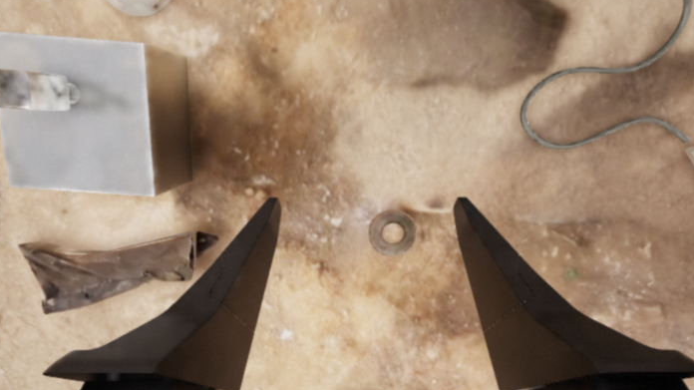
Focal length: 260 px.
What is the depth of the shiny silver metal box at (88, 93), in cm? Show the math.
Actual span ≈ 13.3 cm
Opposite edges: (81, 192), (92, 38)
Span in the image = sqrt((92 - 81)^2 + (192 - 38)^2) = 154 px
Depth = focal length * actual span / span in the image = 260 * 13.3 / 154 = 22.5 cm
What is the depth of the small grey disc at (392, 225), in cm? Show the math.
Actual span ≈ 5.6 cm
Opposite edges: (392, 209), (392, 256)
Span in the image = 256 - 209 = 47 px
Depth = focal length * actual span / span in the image = 260 * 5.6 / 47 = 31.0 cm
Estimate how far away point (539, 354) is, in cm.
7.8
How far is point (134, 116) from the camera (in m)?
0.226
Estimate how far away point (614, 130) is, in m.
0.282
